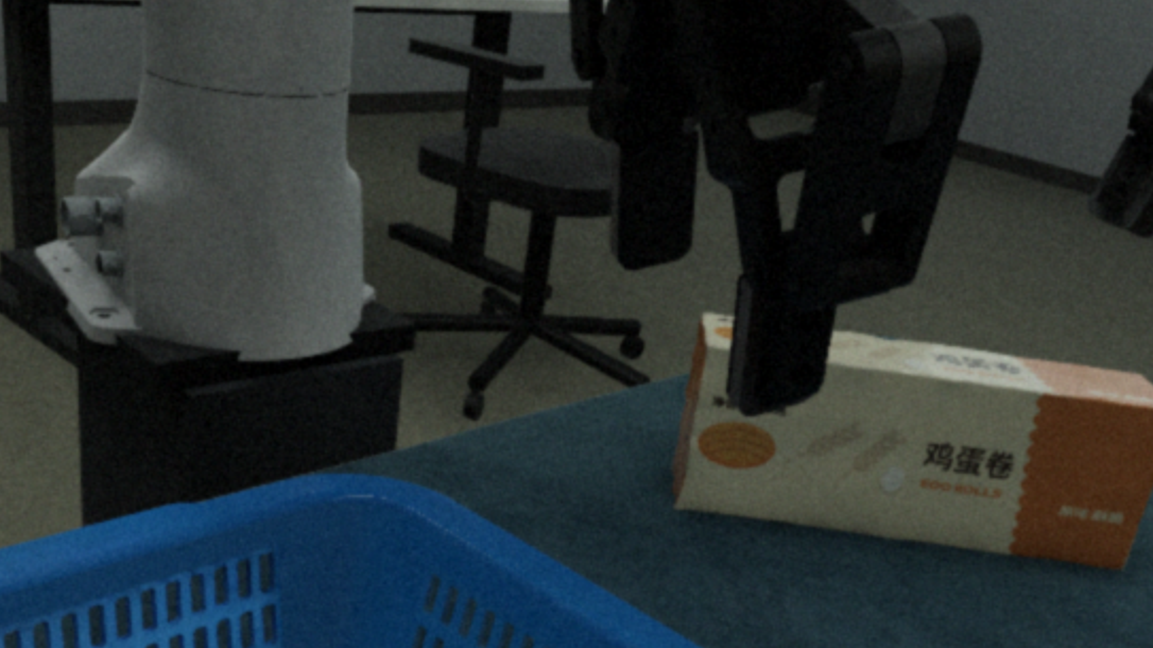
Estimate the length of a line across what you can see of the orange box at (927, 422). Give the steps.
True size ≈ 9.9 cm
Edge pixels: (911, 541), (939, 344)
Apparent size = √((939 - 911)² + (541 - 344)²) = 199 px
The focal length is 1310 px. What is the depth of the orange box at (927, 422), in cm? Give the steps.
Depth = focal length · true size / apparent size = 1310 · 9.9 / 199 = 65.2 cm
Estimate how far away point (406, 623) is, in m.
0.39
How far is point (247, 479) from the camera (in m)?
0.75
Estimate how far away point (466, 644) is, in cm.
37.2
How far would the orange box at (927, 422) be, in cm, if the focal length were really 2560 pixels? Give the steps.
Depth = focal length · true size / apparent size = 2560 · 9.9 / 199 = 127.4 cm
